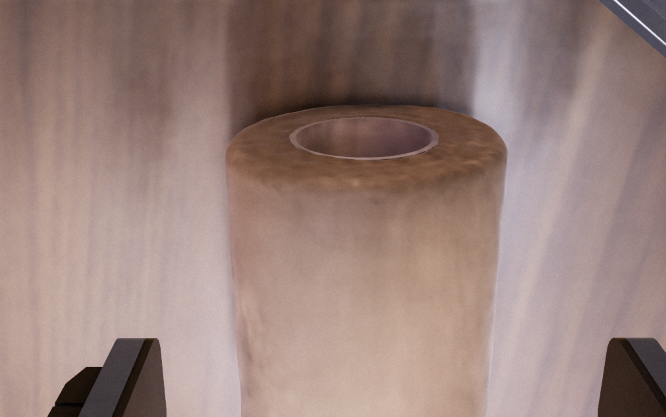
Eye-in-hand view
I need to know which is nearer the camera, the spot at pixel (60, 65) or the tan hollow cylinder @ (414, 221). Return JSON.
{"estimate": "tan hollow cylinder @ (414, 221)"}

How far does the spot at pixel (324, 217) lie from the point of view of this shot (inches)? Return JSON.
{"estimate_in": 5.5}

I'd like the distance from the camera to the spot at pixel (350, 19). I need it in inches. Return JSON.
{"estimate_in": 7.2}

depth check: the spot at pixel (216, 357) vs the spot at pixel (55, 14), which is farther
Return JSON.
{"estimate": "spot at pixel (216, 357)"}

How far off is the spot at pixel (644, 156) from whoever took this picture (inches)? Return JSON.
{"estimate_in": 7.7}

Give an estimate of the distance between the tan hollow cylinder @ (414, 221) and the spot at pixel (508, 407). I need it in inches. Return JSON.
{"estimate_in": 4.2}

